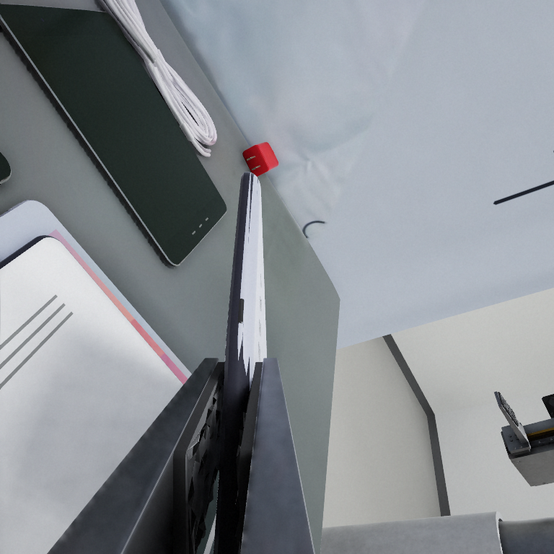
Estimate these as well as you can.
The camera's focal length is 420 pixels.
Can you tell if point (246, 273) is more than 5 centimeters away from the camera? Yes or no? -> Yes
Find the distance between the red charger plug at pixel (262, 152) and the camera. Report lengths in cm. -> Around 52.8 centimeters
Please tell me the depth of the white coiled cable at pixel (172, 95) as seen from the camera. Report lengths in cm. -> Around 41.9 centimeters
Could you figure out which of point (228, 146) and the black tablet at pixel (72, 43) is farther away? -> Point (228, 146)
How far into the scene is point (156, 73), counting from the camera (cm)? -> Around 40.3 centimeters
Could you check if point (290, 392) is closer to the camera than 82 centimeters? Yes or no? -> Yes
